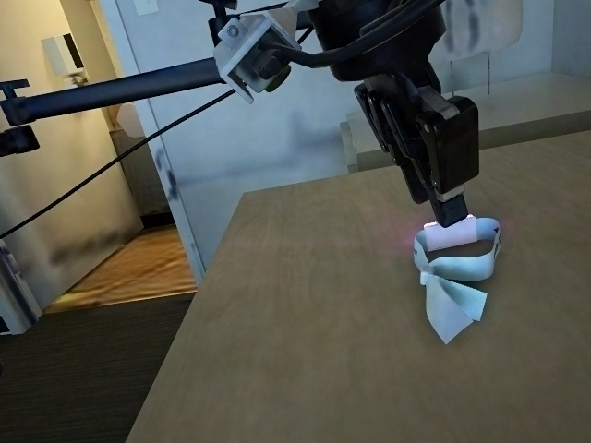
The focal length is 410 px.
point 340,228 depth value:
41.4cm
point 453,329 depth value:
22.9cm
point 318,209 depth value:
47.2cm
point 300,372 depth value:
24.7cm
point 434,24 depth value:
23.3cm
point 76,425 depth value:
126.8cm
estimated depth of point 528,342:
23.2cm
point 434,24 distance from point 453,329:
17.1cm
